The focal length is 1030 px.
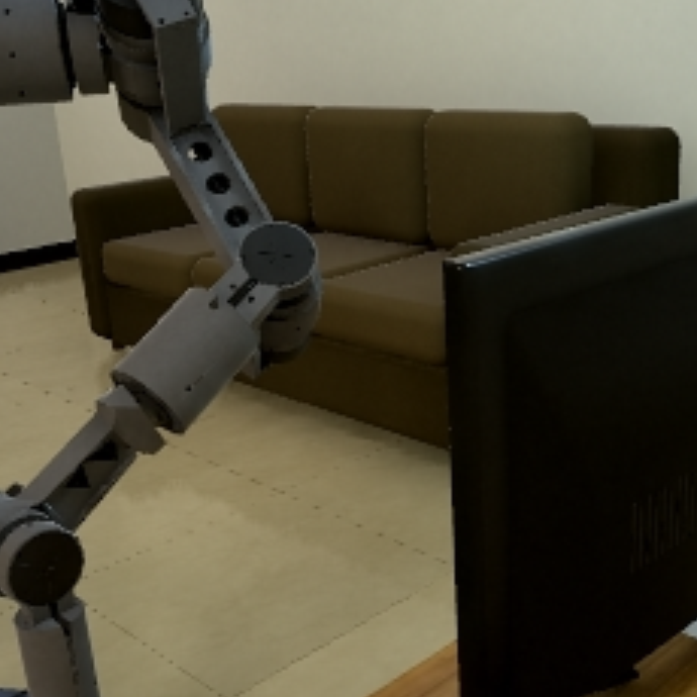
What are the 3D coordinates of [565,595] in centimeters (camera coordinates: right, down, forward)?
(19.2, 21.8, 88.4)

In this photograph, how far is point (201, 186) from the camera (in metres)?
0.935

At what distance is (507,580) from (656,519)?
164mm

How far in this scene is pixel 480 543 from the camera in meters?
0.834

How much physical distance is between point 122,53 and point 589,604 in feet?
2.058

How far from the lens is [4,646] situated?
200.8 centimetres

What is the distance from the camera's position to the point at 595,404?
2.820ft

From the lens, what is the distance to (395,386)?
271.3 centimetres

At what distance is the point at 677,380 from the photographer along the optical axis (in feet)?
3.059

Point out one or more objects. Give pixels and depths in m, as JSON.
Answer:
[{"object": "black television", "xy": [677, 362], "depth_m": 0.933}]

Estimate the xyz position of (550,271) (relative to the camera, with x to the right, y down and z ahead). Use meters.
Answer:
(0.164, -0.062, 0.824)

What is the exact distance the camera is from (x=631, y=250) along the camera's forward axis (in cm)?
89.2

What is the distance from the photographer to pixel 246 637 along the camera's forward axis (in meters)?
1.968
